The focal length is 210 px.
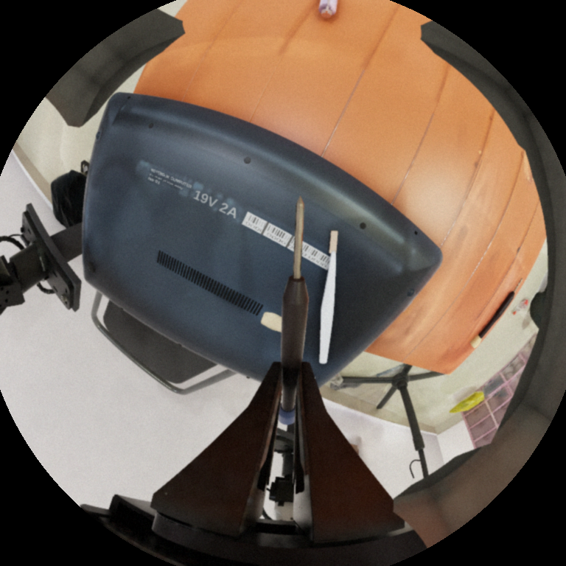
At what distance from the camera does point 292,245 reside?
0.130 m

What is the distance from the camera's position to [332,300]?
0.143m

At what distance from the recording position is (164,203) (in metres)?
0.123

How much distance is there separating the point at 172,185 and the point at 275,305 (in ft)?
0.373

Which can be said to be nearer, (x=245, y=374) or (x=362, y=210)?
(x=362, y=210)

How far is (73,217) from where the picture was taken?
1.599ft

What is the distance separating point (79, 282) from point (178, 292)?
0.705ft

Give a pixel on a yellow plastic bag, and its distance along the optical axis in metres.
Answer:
[463, 406], 0.851 metres

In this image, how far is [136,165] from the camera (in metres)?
0.109

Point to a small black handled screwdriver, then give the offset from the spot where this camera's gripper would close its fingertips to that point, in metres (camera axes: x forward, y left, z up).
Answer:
(296,310), offset (-0.028, -0.001, 0.033)

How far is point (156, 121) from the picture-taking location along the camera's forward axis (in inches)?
3.71

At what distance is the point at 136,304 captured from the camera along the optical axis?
171 mm

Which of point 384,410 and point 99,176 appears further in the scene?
point 384,410

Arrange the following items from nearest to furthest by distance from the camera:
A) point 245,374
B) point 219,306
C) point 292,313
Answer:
1. point 292,313
2. point 219,306
3. point 245,374

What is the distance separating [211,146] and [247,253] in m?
0.075

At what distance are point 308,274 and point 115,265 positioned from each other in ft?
0.578

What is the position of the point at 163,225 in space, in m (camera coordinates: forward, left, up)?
(0.131, 0.087, 0.042)

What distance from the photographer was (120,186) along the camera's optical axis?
0.116 meters

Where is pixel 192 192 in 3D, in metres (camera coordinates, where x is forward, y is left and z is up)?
(0.118, 0.059, 0.059)
